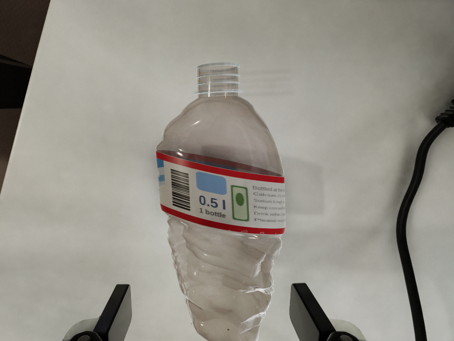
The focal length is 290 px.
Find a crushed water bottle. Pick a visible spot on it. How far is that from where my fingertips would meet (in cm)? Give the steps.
Where the fingertips would meet: at (209, 283), depth ≈ 17.0 cm
Crushed water bottle: at (225, 239), depth ≈ 17.8 cm
Ahead = object depth - fingertip depth = 17.8 - 17.0 = 0.8 cm
Right of the fingertips ≈ 1.0 cm
Down from the fingertips ≈ -2.4 cm
Distance = √(ahead² + right² + down²) = √(0.8² + 1.0² + (-2.4)²) = 2.7 cm
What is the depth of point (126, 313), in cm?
14.7
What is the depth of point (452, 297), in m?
0.235
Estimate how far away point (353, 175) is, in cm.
21.6
